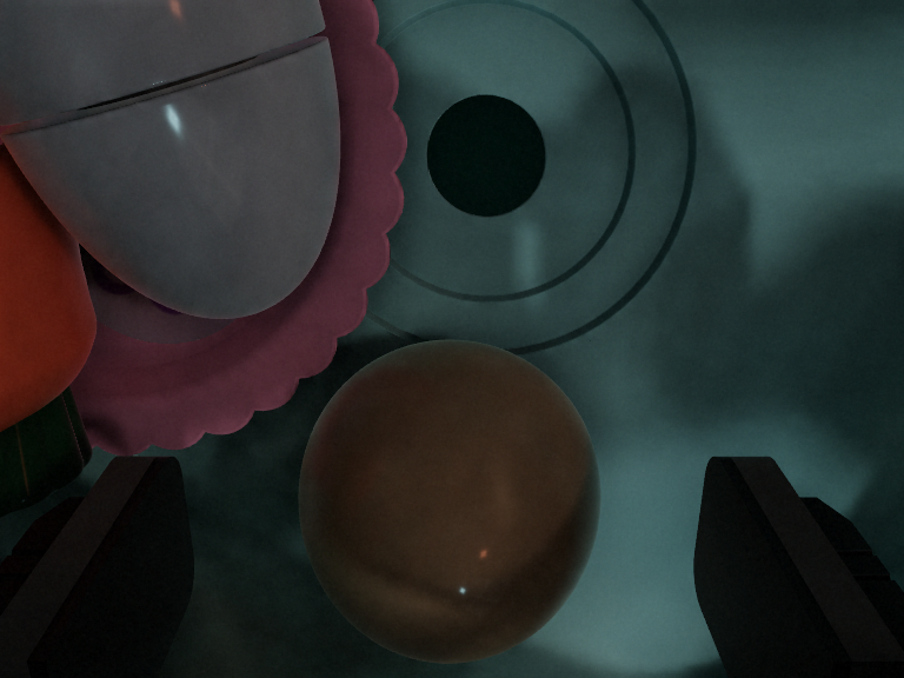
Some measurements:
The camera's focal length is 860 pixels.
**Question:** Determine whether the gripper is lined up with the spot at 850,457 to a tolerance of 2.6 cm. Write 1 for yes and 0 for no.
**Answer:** 0

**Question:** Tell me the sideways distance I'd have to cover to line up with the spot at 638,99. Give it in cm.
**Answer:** right by 2.8

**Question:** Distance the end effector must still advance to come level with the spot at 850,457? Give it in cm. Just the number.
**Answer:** 2.6

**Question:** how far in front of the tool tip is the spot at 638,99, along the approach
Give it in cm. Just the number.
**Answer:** 3.5

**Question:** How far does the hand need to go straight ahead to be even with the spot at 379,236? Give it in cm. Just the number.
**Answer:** 2.4

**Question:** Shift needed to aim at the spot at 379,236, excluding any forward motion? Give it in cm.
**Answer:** left by 0.9 / up by 3.1

